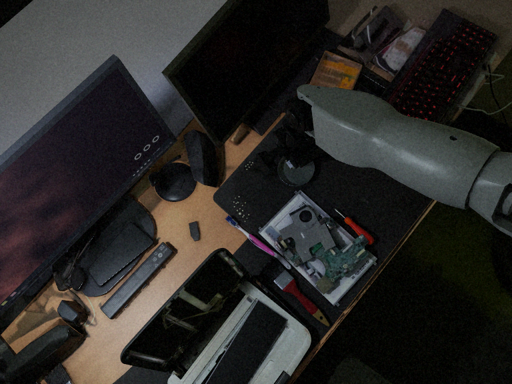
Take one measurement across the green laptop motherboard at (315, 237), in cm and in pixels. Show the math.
Physical size: about 18.7 cm
Opposite edges: (290, 213), (350, 271)
Apparent size = sqrt((350 - 290)^2 + (271 - 213)^2) = 83 px
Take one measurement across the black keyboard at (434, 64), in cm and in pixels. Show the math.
Physical size: about 16.0 cm
Opposite edges: (413, 50), (467, 86)
Apparent size = sqrt((467 - 413)^2 + (86 - 50)^2) = 65 px
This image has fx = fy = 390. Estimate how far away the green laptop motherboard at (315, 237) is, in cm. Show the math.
Depth = focal length * physical size / apparent size = 390 * 18.7 / 83 = 87.9 cm
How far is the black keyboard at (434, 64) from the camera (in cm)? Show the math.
Depth = focal length * physical size / apparent size = 390 * 16.0 / 65 = 96.0 cm
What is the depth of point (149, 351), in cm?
73.5
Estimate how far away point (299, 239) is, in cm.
88.2
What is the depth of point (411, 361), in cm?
144.8
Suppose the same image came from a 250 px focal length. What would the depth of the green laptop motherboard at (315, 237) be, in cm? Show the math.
Depth = focal length * physical size / apparent size = 250 * 18.7 / 83 = 56.3 cm
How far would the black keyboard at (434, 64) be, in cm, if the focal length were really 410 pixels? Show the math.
Depth = focal length * physical size / apparent size = 410 * 16.0 / 65 = 100.9 cm
